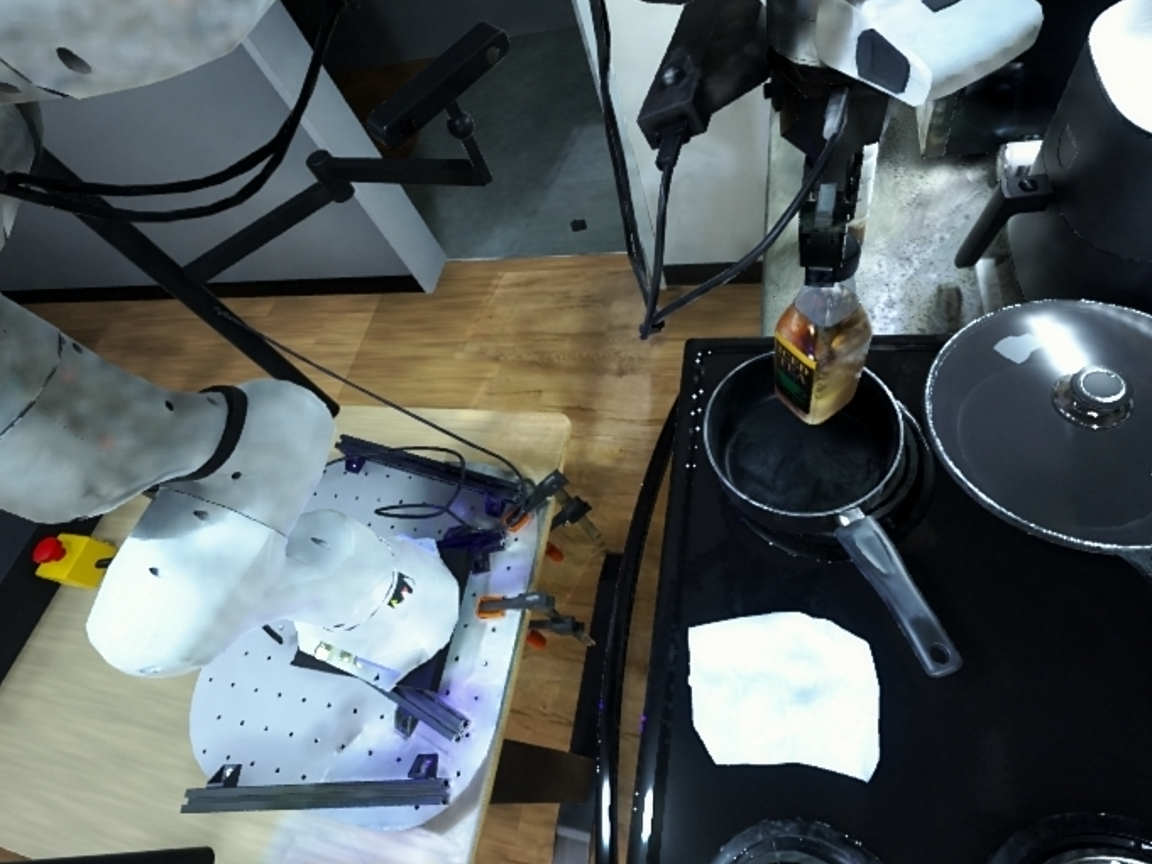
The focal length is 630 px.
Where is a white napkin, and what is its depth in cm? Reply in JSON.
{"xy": [765, 702], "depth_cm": 60.2}
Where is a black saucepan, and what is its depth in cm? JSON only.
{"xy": [811, 481], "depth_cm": 69.4}
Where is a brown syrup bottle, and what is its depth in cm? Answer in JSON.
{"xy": [829, 357], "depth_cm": 52.3}
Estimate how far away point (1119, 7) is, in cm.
64.4
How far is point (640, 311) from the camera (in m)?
2.102
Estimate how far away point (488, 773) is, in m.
0.727
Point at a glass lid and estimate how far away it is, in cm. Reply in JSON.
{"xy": [1129, 465], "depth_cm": 54.9}
